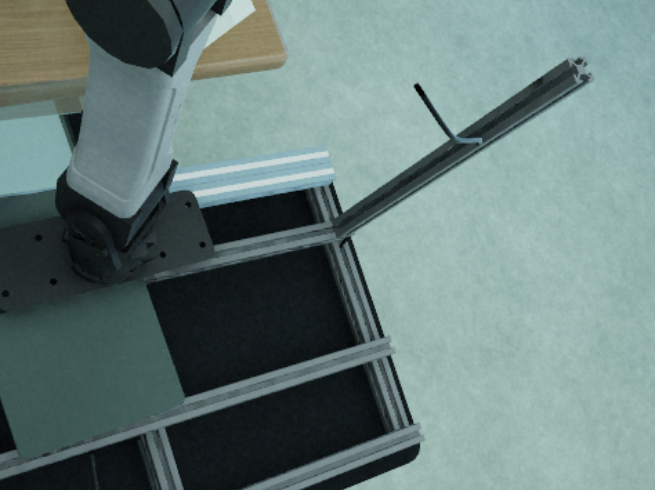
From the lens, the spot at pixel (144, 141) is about 2.0ft away.
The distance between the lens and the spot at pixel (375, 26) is 6.4ft.
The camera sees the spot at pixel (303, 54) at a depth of 6.1ft.
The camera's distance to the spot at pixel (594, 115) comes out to 7.2ft.
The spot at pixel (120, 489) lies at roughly 2.7ft from the camera.
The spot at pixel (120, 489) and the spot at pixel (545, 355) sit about 4.2ft from each other.
